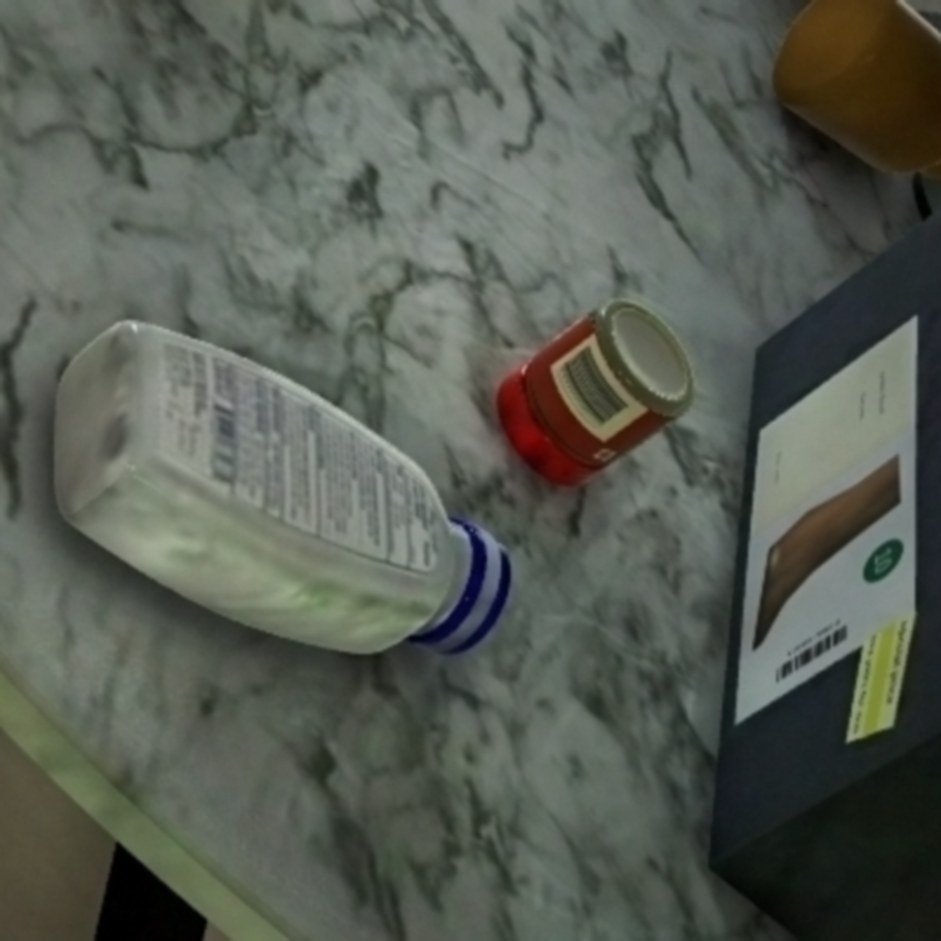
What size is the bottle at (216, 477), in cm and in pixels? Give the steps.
Real size ≈ 12.9 cm
Opposite edges: (56, 397), (460, 599)
Size in the image = sqrt((460 - 56)^2 + (599 - 397)^2) = 452 px
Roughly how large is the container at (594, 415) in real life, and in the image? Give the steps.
Real size ≈ 5.5 cm
Opposite edges: (543, 429), (674, 336)
Size in the image = sqrt((674 - 543)^2 + (429 - 336)^2) = 161 px
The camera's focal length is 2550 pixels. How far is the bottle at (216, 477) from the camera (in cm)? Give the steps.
Distance from the camera = focal length * real size / size in the image = 2550 * 12.9 / 452 = 72.8 cm
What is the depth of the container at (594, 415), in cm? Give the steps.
Distance from the camera = focal length * real size / size in the image = 2550 * 5.5 / 161 = 87.1 cm
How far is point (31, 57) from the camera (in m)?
0.778
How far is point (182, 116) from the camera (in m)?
0.814
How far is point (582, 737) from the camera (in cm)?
78.2
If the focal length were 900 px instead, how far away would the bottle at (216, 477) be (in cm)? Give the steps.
Distance from the camera = focal length * real size / size in the image = 900 * 12.9 / 452 = 25.7 cm
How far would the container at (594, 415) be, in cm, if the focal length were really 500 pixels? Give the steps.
Distance from the camera = focal length * real size / size in the image = 500 * 5.5 / 161 = 17.1 cm
